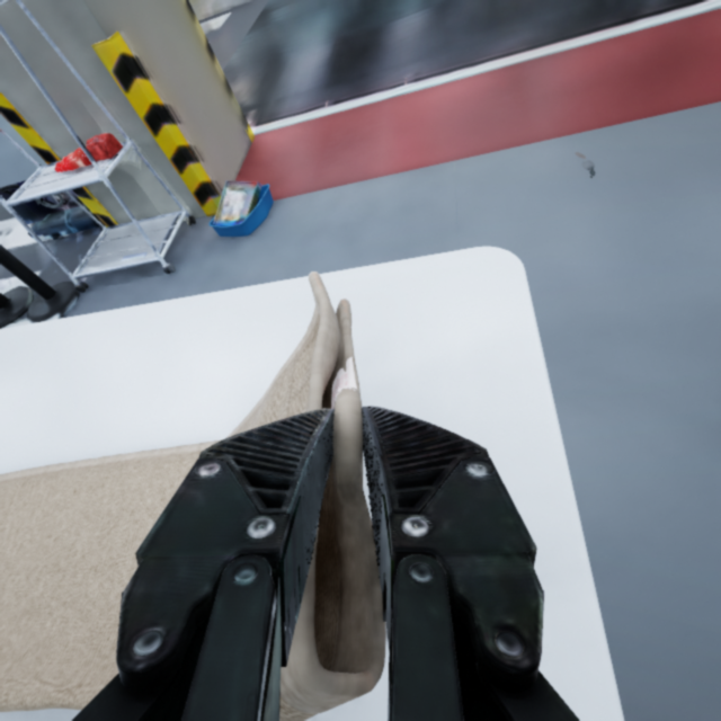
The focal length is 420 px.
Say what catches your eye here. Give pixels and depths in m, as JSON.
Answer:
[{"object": "rack", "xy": [103, 174], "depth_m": 1.680}]

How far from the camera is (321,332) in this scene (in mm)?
174

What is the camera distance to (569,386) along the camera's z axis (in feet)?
3.68

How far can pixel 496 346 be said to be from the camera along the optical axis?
327mm

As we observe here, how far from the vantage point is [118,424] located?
395 mm

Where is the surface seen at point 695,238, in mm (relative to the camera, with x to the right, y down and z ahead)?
(1028, -375, 1285)

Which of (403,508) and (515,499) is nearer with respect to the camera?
(403,508)

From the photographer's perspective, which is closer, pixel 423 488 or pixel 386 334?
pixel 423 488

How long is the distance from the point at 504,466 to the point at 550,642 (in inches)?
3.75

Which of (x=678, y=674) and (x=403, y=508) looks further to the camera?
(x=678, y=674)

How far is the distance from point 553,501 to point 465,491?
20.0cm

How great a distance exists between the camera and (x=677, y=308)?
1167mm

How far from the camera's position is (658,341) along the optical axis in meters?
1.12

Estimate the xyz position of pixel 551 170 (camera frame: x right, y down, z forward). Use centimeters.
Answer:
(75.8, -75.3, 166.3)

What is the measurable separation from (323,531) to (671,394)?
1.18m

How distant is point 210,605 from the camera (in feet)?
0.21

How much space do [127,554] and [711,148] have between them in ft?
6.72

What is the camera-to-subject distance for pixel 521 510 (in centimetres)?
25.5
